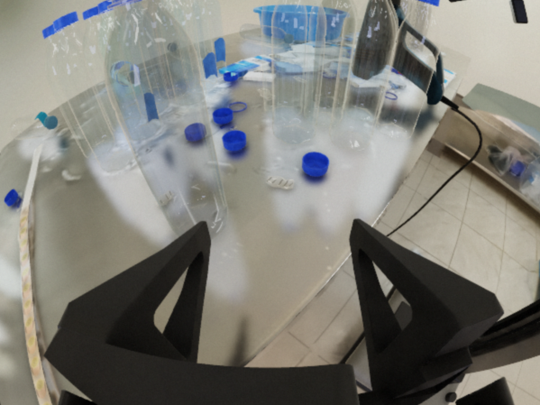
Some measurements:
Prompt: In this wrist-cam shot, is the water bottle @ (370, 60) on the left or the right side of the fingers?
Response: right

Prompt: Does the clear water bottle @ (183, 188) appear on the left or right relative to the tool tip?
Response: left

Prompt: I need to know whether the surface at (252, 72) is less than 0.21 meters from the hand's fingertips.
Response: nope

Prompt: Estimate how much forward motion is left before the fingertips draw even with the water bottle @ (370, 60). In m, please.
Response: 0.148 meters

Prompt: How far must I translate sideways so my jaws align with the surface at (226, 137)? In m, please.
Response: left by 0.062 meters

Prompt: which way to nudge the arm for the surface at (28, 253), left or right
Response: left

